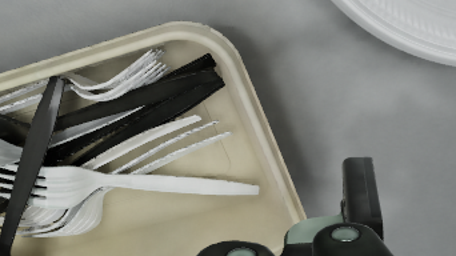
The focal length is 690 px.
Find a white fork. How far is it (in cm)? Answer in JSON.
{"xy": [63, 194], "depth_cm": 38.0}
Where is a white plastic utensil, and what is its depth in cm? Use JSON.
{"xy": [108, 158], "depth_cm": 38.7}
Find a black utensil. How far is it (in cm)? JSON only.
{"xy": [102, 108], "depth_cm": 36.5}
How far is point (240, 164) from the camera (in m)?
0.403
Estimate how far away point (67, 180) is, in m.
0.378
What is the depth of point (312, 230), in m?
0.136
